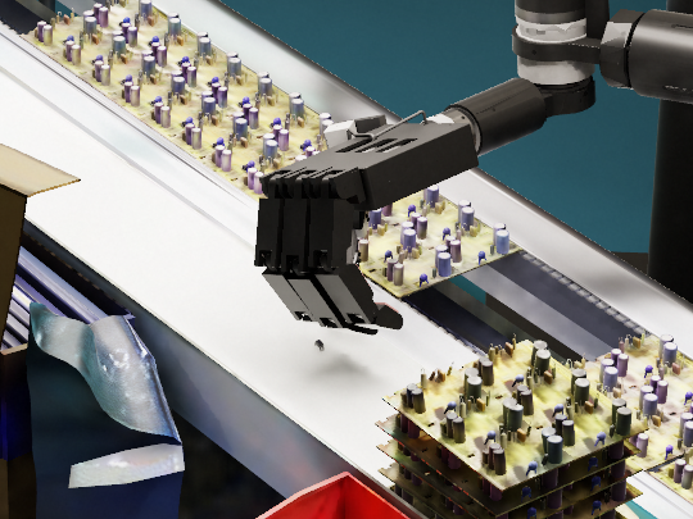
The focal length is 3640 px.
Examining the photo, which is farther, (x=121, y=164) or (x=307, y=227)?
(x=121, y=164)

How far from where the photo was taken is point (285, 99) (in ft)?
11.58

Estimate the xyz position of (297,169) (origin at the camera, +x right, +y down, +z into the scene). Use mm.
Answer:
(-42, -76, 3074)

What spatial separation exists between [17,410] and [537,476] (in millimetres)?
502

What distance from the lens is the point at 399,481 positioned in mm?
2892

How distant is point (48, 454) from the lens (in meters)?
3.01

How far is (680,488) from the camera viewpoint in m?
2.98

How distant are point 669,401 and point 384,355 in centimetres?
24.8

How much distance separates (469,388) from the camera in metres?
2.86

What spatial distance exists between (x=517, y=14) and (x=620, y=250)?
171.8cm

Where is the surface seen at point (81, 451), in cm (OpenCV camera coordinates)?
(-21.9, 15.9, 300.6)

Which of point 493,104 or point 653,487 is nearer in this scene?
point 653,487

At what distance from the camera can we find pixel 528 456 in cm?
280.3

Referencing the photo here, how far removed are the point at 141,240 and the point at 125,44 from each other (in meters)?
0.36

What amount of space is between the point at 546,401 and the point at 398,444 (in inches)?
4.80

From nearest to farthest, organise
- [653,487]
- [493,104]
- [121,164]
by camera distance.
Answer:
[653,487] < [493,104] < [121,164]

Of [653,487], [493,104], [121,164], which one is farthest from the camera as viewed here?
[121,164]

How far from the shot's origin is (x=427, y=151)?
10.085ft

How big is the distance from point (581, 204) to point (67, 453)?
6.850 ft

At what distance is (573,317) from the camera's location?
326.1 centimetres

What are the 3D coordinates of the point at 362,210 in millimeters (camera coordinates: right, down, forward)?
(13, -41, 3044)

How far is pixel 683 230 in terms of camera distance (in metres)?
3.72
